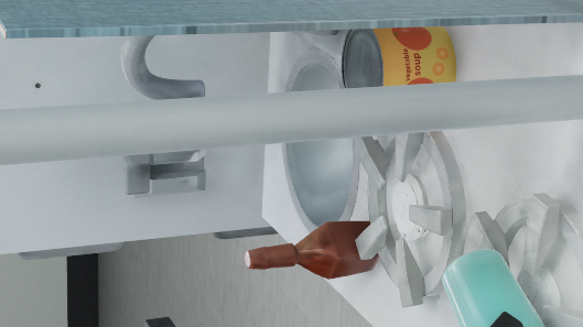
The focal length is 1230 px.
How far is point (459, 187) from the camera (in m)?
0.816
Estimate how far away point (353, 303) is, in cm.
99.4
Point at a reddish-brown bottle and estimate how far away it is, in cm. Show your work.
Position in the image: (326, 255)
Edge pixels: (246, 265), (355, 245)
Span in pixels = √((355 - 246)² + (265 - 245)²) = 111 px
Real span ≈ 8.4 cm
Depth = focal length · real span / span in pixels = 1230 · 8.4 / 111 = 93.1 cm
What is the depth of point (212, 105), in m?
0.557
